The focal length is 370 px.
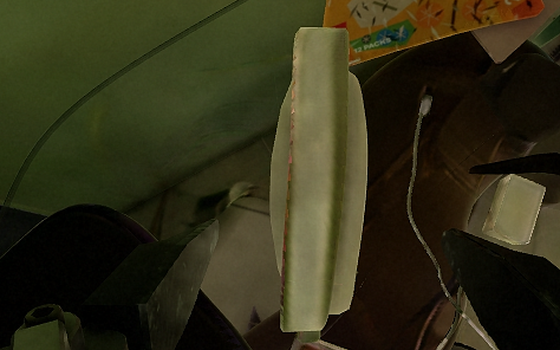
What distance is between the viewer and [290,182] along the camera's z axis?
0.483 feet

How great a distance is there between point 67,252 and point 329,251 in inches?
9.29

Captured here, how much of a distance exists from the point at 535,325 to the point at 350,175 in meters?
0.10

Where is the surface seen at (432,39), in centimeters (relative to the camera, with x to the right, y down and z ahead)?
(16.4, -14.2, 40.4)

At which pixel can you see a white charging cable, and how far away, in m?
[427,99], 0.391 m

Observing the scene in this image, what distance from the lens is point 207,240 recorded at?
115 mm

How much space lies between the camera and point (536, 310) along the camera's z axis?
0.07 meters

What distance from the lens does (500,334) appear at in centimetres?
8.5

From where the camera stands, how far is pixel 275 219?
7.33 inches

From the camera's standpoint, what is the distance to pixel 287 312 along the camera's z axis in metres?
0.17

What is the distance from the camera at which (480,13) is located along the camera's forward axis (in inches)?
15.75

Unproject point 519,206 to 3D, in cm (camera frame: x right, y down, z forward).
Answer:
(22.6, 3.1, 33.9)

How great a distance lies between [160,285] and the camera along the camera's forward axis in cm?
7.7

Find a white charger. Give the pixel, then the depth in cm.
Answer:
[513,209], 33.8 cm
